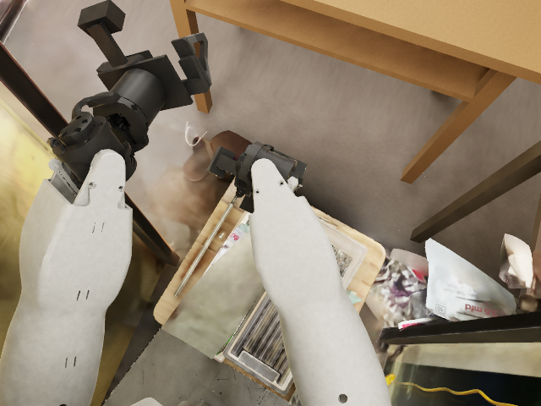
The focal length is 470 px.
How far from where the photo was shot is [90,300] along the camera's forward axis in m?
0.492

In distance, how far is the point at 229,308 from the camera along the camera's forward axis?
2.498 ft

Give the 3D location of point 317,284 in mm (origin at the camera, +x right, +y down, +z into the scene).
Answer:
(53, 92, 531)

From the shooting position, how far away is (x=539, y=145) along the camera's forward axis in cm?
84.5

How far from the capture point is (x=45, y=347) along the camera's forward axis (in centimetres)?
48.0

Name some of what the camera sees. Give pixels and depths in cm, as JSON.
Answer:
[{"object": "metal rod", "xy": [257, 352], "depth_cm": 73.3}, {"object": "plastic case", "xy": [272, 375], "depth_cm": 71.9}]

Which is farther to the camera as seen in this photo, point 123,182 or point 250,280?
point 250,280

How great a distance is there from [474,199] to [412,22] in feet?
1.505

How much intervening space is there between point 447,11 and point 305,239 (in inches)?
22.44

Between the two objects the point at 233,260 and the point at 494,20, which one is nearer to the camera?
the point at 233,260

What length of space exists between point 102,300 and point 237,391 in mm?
754

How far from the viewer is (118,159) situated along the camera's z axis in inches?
18.06

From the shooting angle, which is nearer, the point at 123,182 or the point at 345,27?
the point at 123,182

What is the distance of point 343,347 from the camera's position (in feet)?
1.715

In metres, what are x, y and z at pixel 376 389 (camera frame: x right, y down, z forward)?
(0.119, 0.209, 0.527)

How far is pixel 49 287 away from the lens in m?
0.459

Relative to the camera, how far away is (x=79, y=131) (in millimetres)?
461

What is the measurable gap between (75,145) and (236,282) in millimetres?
391
